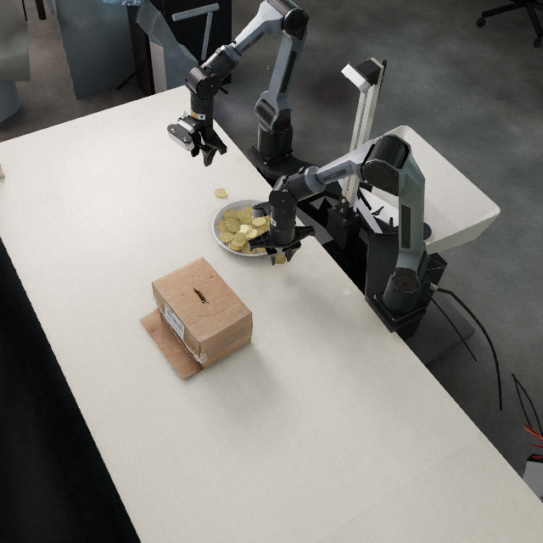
Find the distance between the brown cardboard box at pixel 218,321 and the camera.
4.2 feet

When you look at this photo, can you tell me which of the two, point 203,77 or point 35,137, is positioned farther away from the camera that took it?
Point 35,137

What distance separates point 296,519 from the camera?
3.7 feet

Measure how far point 35,137 and point 296,519 are from each other.
4.2 feet

